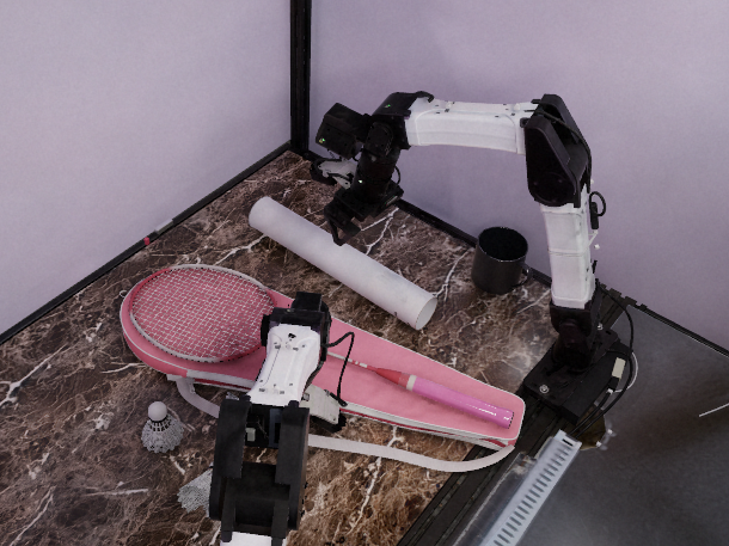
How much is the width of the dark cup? around 0.10 m
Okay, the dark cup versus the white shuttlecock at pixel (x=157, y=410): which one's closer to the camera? the white shuttlecock
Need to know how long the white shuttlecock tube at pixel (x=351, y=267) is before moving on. around 0.39 m
